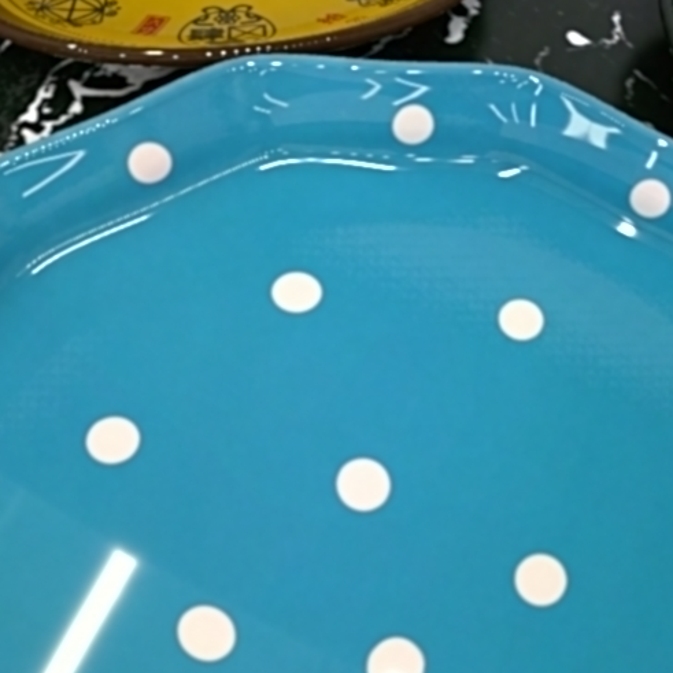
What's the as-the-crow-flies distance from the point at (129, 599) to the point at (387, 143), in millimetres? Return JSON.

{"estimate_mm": 86}

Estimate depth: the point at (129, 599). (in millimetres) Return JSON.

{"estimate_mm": 90}

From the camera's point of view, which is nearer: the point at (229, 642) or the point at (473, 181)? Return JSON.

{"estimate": "point at (229, 642)"}

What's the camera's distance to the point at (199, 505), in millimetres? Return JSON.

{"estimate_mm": 97}

